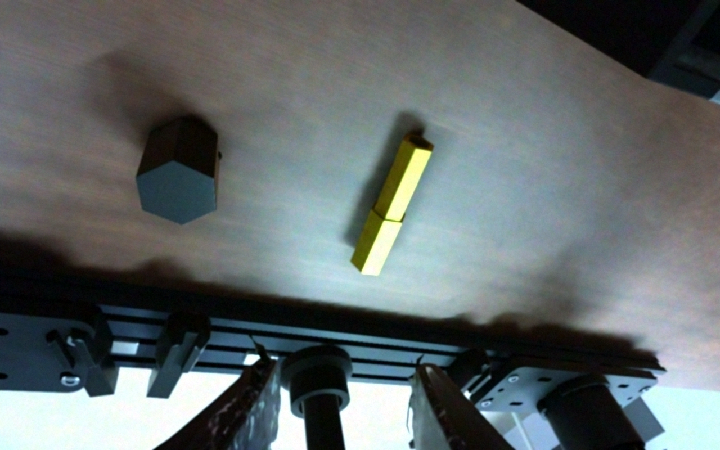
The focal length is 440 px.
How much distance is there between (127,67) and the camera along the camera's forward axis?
7.11 inches

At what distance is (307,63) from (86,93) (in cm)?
9.4

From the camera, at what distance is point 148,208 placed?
18.3 centimetres

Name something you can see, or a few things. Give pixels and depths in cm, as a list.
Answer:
- plug spanner (370,246): 25.1 cm
- dark hexagonal prism (177,167): 17.4 cm

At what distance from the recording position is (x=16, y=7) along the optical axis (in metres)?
0.160

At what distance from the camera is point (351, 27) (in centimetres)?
18.8

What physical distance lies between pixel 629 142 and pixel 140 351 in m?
0.327

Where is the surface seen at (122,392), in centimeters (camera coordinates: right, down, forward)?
(-87.4, 61.7, 160.4)

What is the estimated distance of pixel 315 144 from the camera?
0.222m

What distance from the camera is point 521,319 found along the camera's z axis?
374 millimetres

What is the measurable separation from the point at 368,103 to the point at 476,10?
0.205 ft

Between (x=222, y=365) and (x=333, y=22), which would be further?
(x=222, y=365)

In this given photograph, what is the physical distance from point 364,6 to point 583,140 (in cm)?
15.4

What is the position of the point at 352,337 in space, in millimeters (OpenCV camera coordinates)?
(-5, 79, 309)

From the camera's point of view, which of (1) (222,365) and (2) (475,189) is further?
(1) (222,365)

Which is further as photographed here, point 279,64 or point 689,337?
point 689,337

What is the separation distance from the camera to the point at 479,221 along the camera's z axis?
0.930ft

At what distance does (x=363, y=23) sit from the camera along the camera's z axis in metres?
0.188
